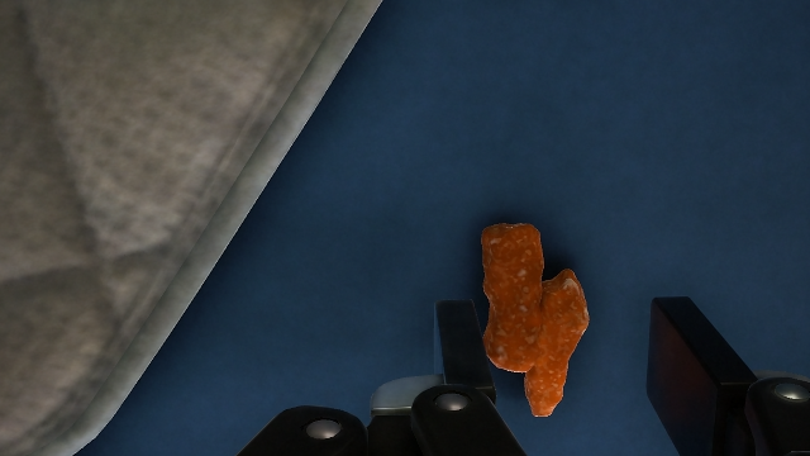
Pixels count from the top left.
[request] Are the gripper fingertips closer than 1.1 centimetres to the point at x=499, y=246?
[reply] No
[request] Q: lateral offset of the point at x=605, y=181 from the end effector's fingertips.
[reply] 1.2 centimetres right
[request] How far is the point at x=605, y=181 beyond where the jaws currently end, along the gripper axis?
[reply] 2.0 centimetres
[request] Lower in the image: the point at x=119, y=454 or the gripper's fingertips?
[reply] The point at x=119, y=454
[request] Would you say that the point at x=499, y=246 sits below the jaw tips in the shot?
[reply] No
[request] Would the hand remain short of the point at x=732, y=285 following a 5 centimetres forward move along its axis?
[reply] No
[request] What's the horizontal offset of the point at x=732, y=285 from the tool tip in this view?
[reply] 4.1 centimetres right
